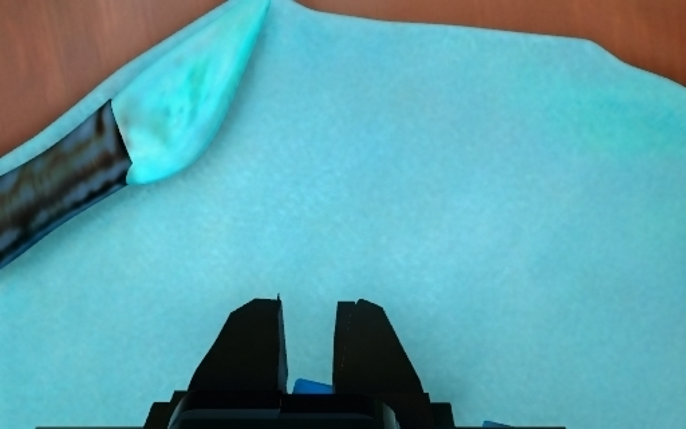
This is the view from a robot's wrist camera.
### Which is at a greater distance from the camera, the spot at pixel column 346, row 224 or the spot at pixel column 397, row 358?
The spot at pixel column 346, row 224.

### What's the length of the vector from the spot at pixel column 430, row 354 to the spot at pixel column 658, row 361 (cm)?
About 6.6 centimeters.

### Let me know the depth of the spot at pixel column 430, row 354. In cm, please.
About 17.2 centimeters.

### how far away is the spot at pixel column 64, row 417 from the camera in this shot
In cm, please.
About 17.1 centimeters.

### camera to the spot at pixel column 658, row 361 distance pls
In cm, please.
About 17.3 centimeters.

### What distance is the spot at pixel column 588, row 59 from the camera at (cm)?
About 16.7 centimeters.

